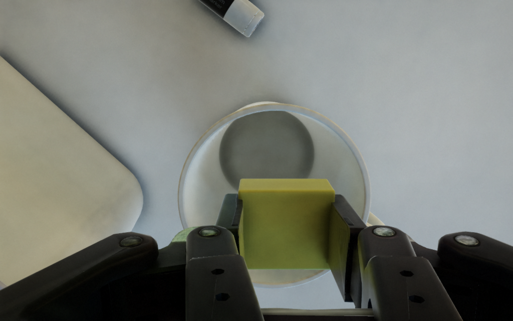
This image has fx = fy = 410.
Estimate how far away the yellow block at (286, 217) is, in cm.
14.0
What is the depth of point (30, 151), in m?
0.20
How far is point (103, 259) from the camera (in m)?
0.09
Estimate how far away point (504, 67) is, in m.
0.27
